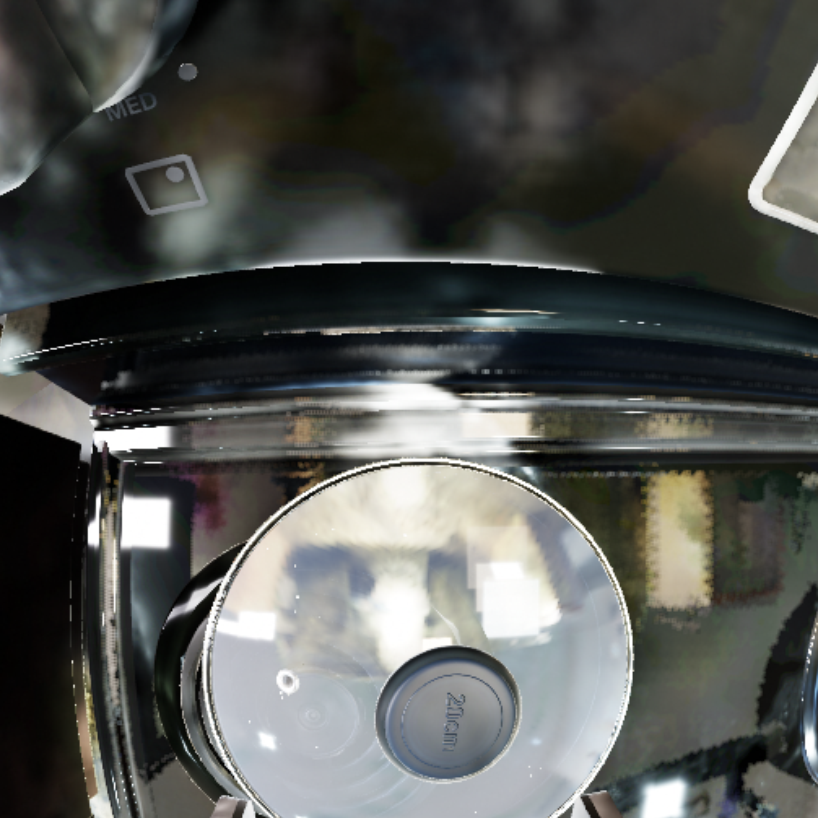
Operator: fingers to the clear glass lid how far
(Unit: centimetres) Number only.
Robot: 5.5
Operator: Tell me the sideways offset of the point at (51,691) relative to the end effector. (Unit: centimetres) Number only. Use signs: + is right.
Robot: -23.9
Operator: what's the forward distance to the point at (522,399) from the fingertips along the approach axis
(Unit: centimetres) Number only.
Robot: 14.5
